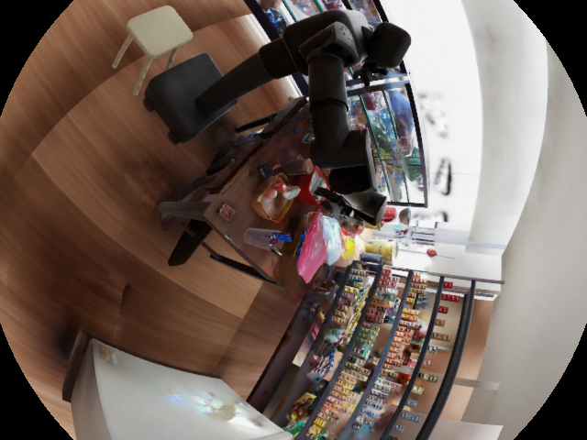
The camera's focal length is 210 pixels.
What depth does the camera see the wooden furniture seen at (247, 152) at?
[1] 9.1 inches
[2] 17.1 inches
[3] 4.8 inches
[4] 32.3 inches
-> 4
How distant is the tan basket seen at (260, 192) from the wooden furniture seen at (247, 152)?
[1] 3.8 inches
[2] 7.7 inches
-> 2
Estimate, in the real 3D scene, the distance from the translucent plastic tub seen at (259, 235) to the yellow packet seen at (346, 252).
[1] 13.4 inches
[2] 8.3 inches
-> 1
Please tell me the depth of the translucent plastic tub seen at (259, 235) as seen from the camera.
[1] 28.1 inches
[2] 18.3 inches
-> 1
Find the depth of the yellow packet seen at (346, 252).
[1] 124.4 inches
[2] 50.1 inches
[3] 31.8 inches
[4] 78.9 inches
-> 3
